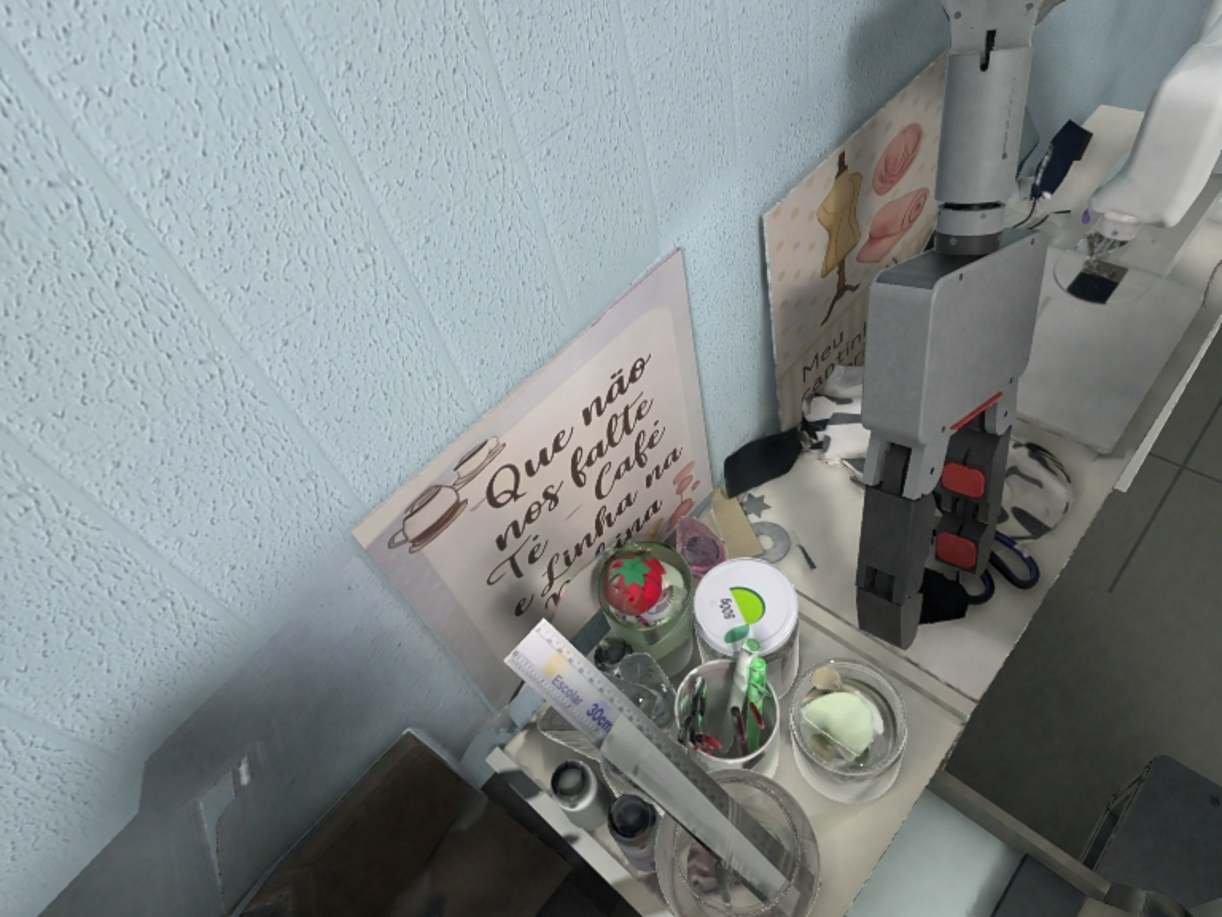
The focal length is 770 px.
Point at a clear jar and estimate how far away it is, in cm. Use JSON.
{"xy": [834, 779], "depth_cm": 56.1}
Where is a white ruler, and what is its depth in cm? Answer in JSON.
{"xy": [538, 651], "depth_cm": 46.7}
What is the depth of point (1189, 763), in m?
1.226
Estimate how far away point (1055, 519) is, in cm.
72.2
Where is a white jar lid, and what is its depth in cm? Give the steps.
Location: (769, 608)
Endpoints: (692, 607), (798, 607)
Apparent span = 798 - 692 = 106 px
Real span ~ 8.3 cm
Distance = focal length * real span / apparent span = 770 * 8.3 / 106 = 60.3 cm
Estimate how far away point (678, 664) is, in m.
0.700
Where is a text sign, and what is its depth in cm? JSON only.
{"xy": [492, 558], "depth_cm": 56.4}
